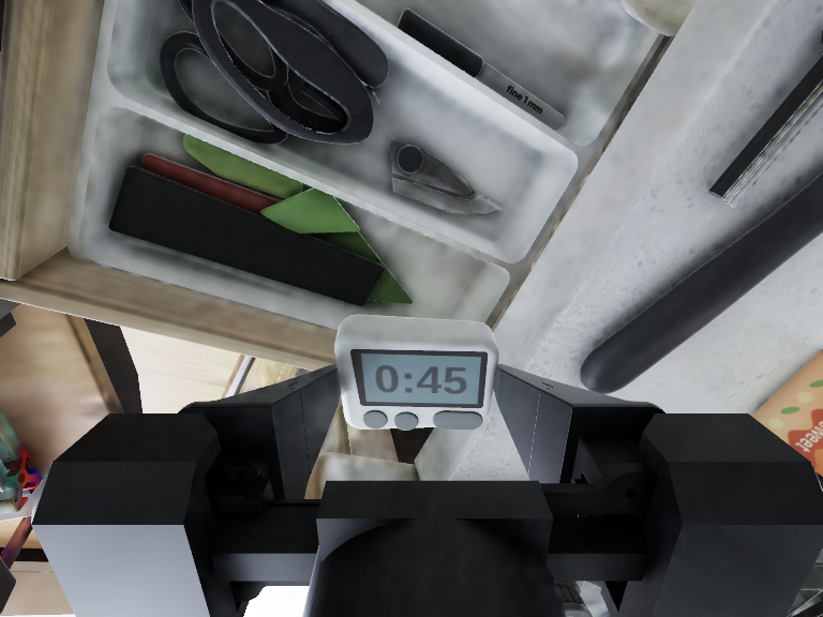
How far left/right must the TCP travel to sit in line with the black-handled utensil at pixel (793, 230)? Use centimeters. Roughly 16.7 centimeters to the right.
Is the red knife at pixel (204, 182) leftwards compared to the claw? yes
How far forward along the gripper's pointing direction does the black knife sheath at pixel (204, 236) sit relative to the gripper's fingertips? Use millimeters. It's 101 millimeters.
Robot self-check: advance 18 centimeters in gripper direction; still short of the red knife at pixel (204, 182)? no
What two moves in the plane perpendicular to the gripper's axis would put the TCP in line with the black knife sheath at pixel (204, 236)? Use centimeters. The gripper should go 14.4 centimeters to the left and 4.5 centimeters up.
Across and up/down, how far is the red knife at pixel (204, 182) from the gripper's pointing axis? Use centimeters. To line the gripper up with the red knife at pixel (204, 182) in its own frame, it should move 14.1 centimeters to the left and 7.9 centimeters up.
